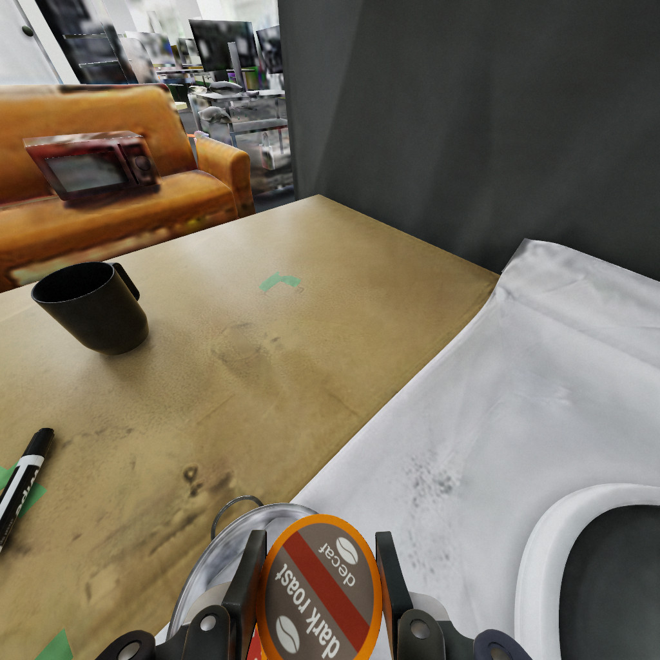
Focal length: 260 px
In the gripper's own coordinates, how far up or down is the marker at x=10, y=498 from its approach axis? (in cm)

down 4.2

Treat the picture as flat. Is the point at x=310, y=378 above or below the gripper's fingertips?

Above.

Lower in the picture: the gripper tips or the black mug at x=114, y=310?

The gripper tips.

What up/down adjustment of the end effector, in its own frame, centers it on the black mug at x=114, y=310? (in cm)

up 13.7

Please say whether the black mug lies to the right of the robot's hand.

No.

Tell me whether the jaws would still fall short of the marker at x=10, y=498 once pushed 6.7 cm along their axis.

Yes.

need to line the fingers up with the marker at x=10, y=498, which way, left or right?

left

